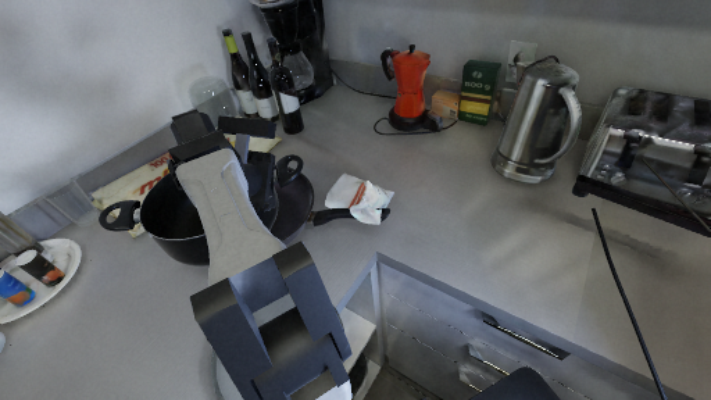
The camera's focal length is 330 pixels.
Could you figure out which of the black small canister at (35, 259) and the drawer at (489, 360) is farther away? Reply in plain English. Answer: Probably the drawer.
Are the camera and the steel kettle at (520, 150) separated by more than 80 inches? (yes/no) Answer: no
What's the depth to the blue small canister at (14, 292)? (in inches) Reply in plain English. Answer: Depth: 28.2 inches.
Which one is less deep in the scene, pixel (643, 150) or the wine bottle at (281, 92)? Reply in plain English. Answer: Pixel (643, 150) is nearer the lens.
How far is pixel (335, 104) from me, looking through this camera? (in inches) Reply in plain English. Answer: Depth: 49.3 inches.
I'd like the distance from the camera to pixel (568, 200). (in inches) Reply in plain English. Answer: About 32.1 inches.
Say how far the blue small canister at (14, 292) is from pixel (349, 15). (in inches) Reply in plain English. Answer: Estimated: 46.8 inches.
